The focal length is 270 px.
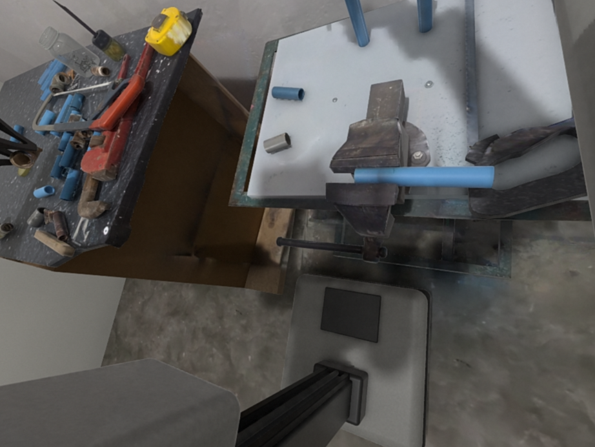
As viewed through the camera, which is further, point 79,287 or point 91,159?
point 79,287

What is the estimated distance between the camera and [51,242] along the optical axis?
1.682 ft

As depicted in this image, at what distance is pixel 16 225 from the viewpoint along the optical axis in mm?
657

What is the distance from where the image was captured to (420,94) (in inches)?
17.23

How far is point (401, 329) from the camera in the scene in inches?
34.63

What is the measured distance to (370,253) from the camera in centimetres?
36.4

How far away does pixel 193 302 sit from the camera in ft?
5.02

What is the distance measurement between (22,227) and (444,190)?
90.0cm

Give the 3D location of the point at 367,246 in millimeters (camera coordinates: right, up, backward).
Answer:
(93, -30, -369)

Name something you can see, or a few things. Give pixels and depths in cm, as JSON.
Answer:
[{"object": "brown bench vise", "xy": [373, 142], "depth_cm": 33.4}, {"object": "blue pipe", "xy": [408, 174], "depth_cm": 28.9}, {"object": "black handled hacksaw", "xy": [515, 143], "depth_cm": 34.4}, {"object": "orange handled hacksaw", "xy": [133, 88], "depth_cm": 49.9}, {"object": "large red pipe wrench", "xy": [104, 158], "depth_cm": 49.3}]

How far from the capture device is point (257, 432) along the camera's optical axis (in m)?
0.46

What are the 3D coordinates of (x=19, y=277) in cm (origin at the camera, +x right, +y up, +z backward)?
(-141.6, -27.2, -136.0)

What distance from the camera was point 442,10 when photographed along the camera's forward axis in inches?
18.04

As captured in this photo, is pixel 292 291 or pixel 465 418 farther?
pixel 292 291

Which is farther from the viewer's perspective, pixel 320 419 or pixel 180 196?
pixel 180 196

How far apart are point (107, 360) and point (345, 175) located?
202.8cm

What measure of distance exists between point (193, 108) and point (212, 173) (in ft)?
0.66

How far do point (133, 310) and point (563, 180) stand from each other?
6.718 feet
